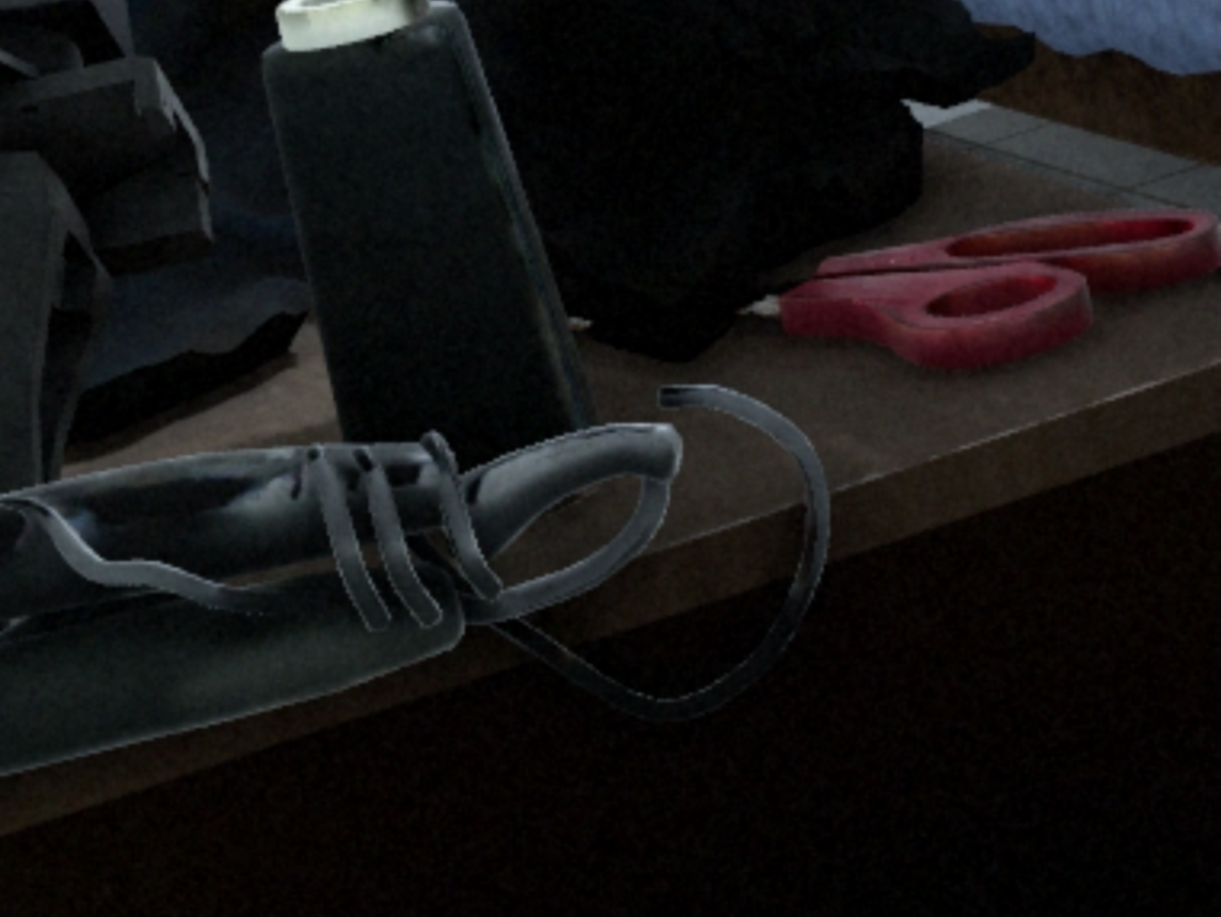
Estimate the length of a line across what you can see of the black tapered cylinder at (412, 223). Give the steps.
Physical span ≈ 5.0 cm
Edges: (305, 260), (522, 186)
Span in the image = √((522 − 305)² + (260 − 186)²) = 229 px
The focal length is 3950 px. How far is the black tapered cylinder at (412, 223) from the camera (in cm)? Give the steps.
Distance from the camera = focal length × physical span / span in the image = 3950 × 5.0 / 229 = 86.2 cm
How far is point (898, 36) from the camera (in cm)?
120.4
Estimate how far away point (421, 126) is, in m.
0.839
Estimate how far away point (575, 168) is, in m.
1.050
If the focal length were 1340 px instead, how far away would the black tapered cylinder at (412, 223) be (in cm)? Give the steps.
Distance from the camera = focal length × physical span / span in the image = 1340 × 5.0 / 229 = 29.3 cm
